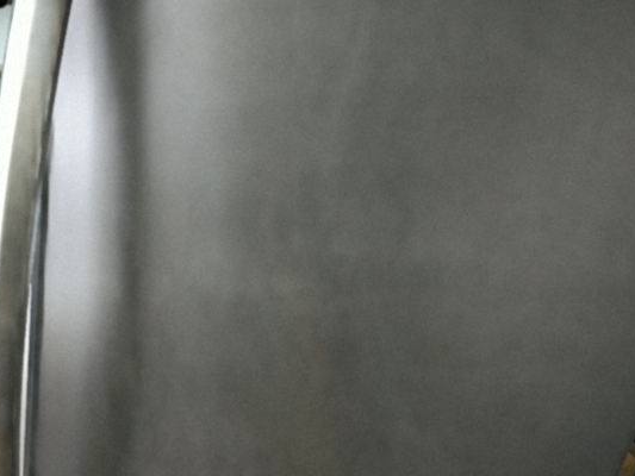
The surface at (203, 267) closer than 0.3 metres to the lens? (Y/N)
N
Under 0.3 metres from the camera, the surface at (95, 129)? (Y/N)
N
What's the camera's distance to the surface at (179, 48)? No need to be exact.
approx. 0.55 metres
Length of the straight line joining the surface at (120, 52) and the surface at (203, 267)? No need to be exact.
approx. 0.15 metres
camera to the surface at (120, 52) distance pls
No need to be exact.
approx. 0.57 metres
